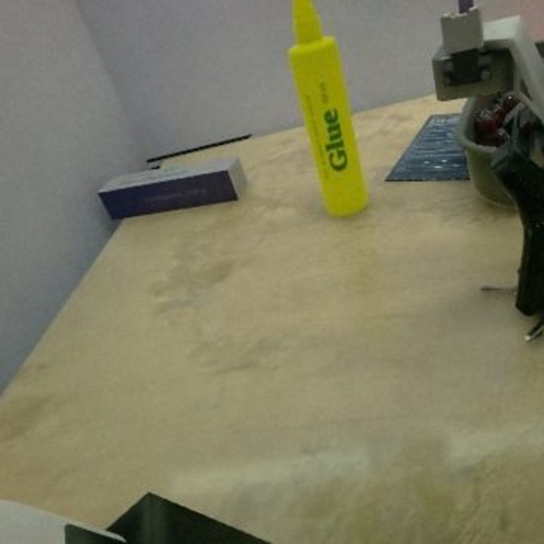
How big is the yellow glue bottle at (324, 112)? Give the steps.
Real span ≈ 16.7 cm
Edge pixels: (311, 42), (345, 216)
Apparent span = √((345 - 311)² + (216 - 42)²) = 177 px
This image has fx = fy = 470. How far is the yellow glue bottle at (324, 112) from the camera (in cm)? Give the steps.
Distance = focal length × real span / apparent span = 470 × 16.7 / 177 = 44.3 cm
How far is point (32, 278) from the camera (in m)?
0.500
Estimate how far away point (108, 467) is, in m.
0.302
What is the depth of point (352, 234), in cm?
46.4
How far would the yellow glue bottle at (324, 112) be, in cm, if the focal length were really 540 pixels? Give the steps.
Distance = focal length × real span / apparent span = 540 × 16.7 / 177 = 50.9 cm
